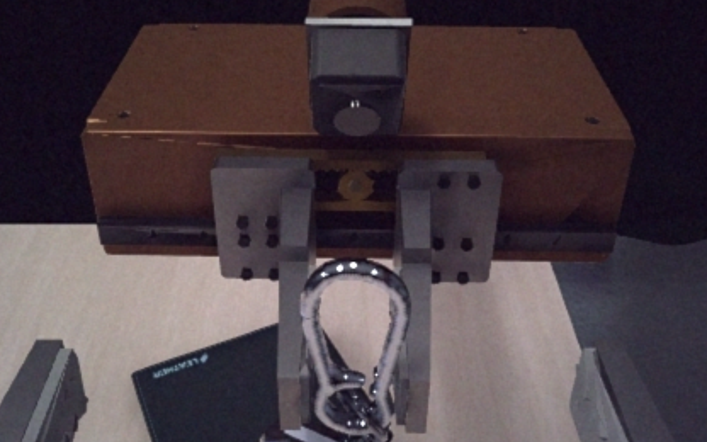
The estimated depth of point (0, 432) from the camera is twelve centimetres.
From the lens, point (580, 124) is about twenty-three centimetres away.
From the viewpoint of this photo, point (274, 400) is forty-two centimetres away.
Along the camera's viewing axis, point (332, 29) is twenty-one centimetres out.
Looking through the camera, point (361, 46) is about twenty-one centimetres away.
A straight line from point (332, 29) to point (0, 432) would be thirteen centimetres long.
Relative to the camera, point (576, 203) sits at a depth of twenty-four centimetres.
